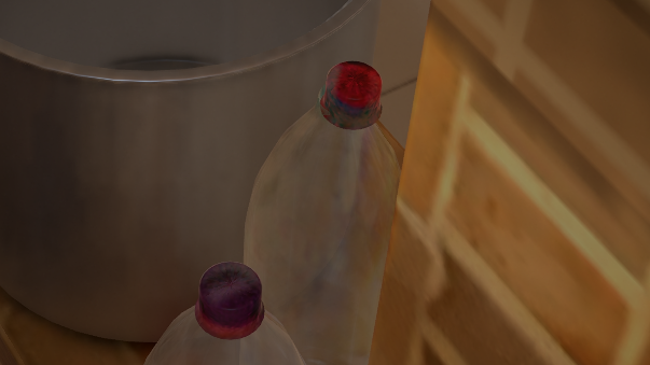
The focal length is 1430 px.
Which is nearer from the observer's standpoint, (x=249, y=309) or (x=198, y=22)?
(x=249, y=309)

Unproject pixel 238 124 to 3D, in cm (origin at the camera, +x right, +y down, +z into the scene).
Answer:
(-5.3, -3.6, 88.4)

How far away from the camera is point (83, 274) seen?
38.85 inches

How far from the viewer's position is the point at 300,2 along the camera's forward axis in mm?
1133

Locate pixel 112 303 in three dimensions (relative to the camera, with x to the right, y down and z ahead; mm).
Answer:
(-149, 85, 1007)

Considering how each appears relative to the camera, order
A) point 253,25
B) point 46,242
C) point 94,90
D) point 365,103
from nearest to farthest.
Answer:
point 365,103 < point 94,90 < point 46,242 < point 253,25

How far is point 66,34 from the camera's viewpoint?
3.838 ft

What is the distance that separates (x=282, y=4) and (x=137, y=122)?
31.6cm

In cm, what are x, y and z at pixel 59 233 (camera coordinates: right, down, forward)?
(-17.8, 3.4, 95.9)

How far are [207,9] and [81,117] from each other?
34.4cm

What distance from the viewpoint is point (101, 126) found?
2.844 feet

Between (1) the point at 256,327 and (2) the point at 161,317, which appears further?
(2) the point at 161,317

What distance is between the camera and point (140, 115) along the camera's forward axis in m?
0.858

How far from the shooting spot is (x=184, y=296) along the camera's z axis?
39.55 inches

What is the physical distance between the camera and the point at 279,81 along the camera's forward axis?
87.4 cm

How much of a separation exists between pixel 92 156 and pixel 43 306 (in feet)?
0.630

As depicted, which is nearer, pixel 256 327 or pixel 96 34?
pixel 256 327

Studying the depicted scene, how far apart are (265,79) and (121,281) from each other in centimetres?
20.7

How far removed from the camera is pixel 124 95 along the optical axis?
33.24 inches

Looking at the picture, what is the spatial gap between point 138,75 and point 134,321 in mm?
254

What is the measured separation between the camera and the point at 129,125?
0.865 m

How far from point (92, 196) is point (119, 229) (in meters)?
0.035

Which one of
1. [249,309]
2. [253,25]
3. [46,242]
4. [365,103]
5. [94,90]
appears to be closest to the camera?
[249,309]
